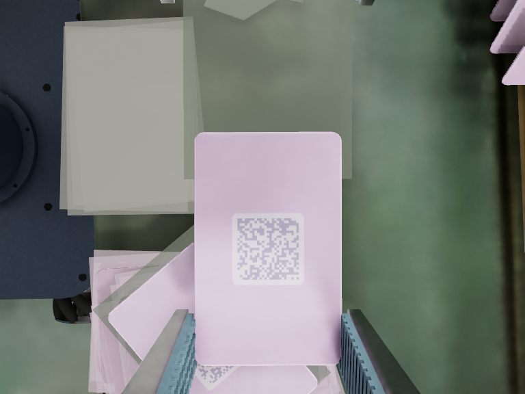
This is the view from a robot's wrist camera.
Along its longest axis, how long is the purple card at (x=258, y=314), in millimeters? 85
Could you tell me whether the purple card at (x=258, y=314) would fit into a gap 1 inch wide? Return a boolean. false
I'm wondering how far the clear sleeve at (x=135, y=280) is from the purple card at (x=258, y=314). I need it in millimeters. 66
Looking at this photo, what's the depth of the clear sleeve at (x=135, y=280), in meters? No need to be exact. 0.20
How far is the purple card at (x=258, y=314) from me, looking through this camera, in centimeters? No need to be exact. 16
